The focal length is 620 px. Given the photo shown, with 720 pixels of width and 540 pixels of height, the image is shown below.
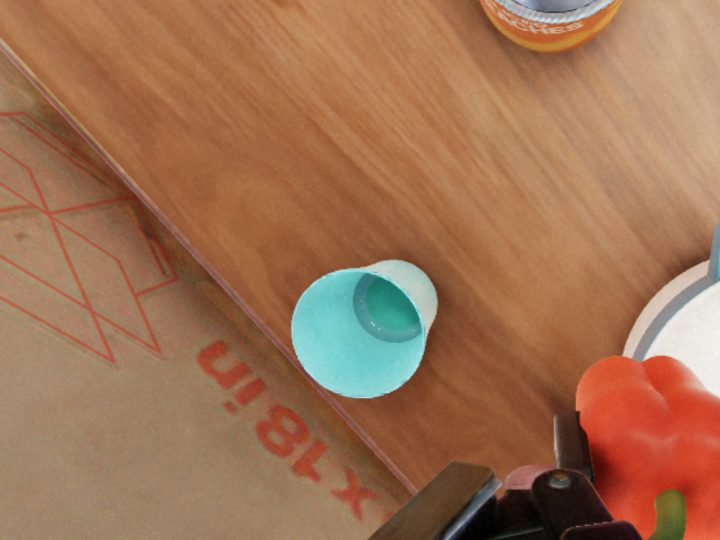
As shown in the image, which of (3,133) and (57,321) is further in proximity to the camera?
(3,133)

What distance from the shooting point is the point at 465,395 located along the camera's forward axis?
11.68 inches

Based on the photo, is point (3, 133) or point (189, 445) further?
point (3, 133)

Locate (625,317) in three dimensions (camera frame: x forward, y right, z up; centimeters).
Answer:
(27.0, 12.5, -2.1)

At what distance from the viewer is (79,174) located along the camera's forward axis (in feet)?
1.186

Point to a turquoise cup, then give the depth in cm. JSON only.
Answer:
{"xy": [356, 342], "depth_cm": 28.3}

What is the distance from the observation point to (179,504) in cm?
26.3

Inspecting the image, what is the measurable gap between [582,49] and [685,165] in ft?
0.218

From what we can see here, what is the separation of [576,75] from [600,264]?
0.269ft

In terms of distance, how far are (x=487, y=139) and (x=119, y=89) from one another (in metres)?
0.160

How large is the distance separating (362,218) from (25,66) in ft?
0.504

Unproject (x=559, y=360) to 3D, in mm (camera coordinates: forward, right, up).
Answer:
(281, 96, -43)

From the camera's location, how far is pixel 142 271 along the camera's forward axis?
1.119 ft

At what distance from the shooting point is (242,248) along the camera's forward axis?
31.6 centimetres

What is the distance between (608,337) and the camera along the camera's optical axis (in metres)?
0.273

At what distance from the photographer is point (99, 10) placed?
1.037ft

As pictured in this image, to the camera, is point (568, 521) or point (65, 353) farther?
point (65, 353)

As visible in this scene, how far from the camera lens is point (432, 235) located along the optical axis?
11.42 inches
